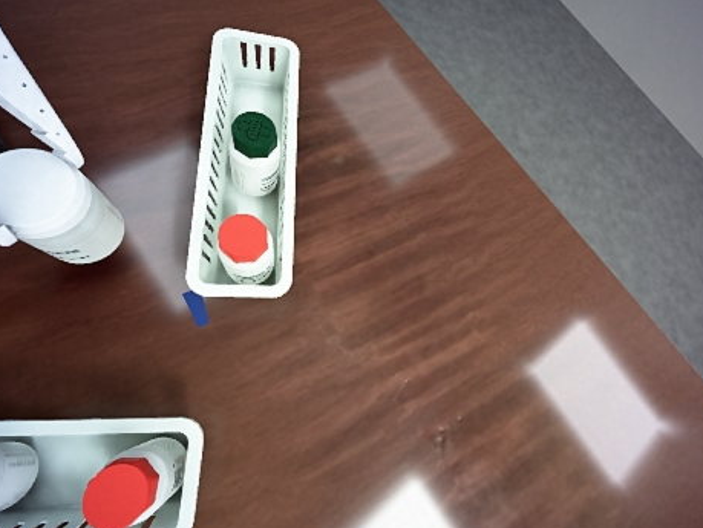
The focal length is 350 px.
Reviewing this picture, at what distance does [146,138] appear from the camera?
362 mm

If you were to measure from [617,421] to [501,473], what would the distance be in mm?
157

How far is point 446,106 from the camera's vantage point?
0.46m

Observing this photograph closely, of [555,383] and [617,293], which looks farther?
[617,293]

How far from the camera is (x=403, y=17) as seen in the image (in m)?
1.58

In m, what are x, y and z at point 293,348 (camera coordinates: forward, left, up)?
(0.335, 0.055, -0.080)

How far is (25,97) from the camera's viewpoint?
0.14 metres

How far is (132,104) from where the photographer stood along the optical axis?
1.211ft

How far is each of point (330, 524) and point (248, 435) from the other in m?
0.10

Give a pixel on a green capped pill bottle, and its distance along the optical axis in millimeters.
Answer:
[5,482], 232 millimeters

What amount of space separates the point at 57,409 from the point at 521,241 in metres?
0.48

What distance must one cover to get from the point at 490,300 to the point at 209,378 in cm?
29.9

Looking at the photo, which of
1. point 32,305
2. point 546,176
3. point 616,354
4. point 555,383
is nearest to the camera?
point 32,305

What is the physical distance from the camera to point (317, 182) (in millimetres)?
389

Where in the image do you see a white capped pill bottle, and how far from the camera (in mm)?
(29,189), 160 mm

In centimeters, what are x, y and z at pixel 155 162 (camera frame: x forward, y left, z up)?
(35.7, 19.5, 10.1)

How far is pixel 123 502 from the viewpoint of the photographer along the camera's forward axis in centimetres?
21.1

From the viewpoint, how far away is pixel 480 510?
0.33m

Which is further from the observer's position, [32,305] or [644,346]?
[644,346]
